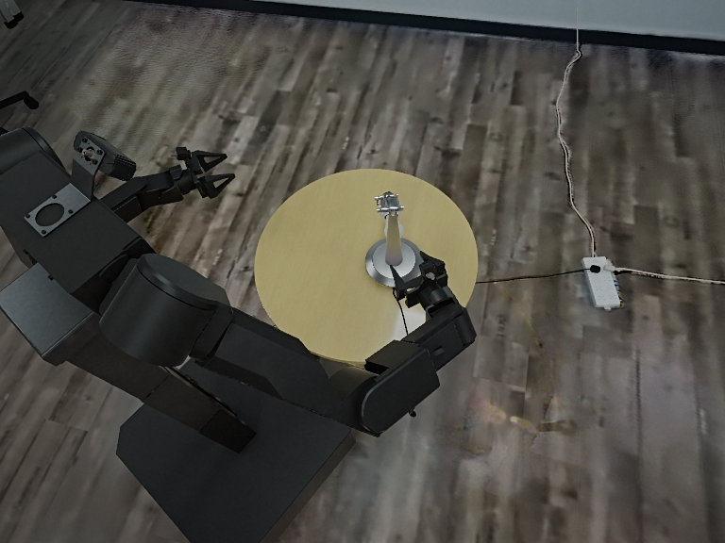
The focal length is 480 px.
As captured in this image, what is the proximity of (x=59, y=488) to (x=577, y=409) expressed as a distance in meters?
1.925

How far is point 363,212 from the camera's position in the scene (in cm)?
137.0

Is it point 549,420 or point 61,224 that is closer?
point 61,224

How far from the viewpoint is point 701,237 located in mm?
2069

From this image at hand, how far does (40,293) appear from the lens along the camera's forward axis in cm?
73.3

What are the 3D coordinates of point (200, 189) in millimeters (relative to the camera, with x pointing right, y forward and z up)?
(-421, 1236, 212)

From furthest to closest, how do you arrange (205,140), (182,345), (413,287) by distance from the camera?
(205,140)
(413,287)
(182,345)

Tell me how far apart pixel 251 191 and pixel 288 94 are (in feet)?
2.300

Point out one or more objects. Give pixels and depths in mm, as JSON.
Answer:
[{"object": "white power strip", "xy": [601, 277], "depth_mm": 1974}]

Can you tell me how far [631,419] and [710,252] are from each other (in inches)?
33.93

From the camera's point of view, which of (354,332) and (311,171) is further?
(311,171)

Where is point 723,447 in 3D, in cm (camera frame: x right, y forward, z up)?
(126.1, 166.0, -61.5)

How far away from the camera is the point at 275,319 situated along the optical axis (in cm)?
122.5

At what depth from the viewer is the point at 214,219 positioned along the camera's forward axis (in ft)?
7.544

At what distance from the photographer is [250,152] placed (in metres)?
2.498

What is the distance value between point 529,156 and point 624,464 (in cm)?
142.5

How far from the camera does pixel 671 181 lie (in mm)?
2223

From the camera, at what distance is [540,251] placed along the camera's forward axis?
209.0 cm
